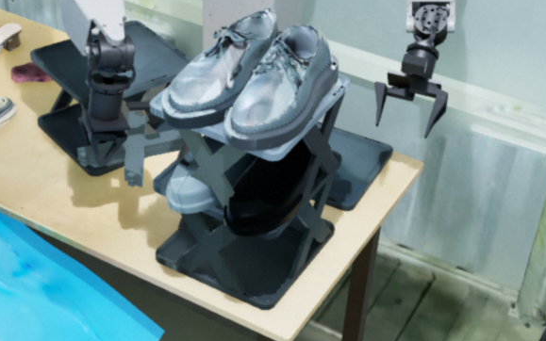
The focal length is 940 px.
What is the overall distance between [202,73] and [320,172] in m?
0.302

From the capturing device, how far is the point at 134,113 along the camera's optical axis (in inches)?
71.59

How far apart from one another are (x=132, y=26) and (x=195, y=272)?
2.140 ft

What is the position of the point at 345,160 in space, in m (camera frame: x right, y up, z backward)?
(0.154, 0.021, -1.986)

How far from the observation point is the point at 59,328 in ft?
5.645

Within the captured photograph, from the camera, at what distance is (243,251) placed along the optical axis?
1739 millimetres

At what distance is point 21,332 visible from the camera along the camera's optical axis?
5.470 feet

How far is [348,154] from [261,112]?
0.609m

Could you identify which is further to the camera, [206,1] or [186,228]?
[206,1]

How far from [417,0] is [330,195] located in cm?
42.1

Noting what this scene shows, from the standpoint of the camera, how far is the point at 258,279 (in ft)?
5.513

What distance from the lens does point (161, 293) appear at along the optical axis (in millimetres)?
2609

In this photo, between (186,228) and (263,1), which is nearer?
(186,228)

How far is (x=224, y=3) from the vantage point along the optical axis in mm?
2117

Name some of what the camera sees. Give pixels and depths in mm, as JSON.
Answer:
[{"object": "tall black shoe rack", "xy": [277, 264], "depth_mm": 1715}, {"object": "black leather shoe", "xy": [262, 105], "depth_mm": 1432}]

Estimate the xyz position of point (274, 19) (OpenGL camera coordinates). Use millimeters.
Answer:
(3, 252, -1561)

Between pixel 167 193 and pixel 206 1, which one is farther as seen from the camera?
pixel 206 1

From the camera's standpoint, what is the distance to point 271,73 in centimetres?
146.3
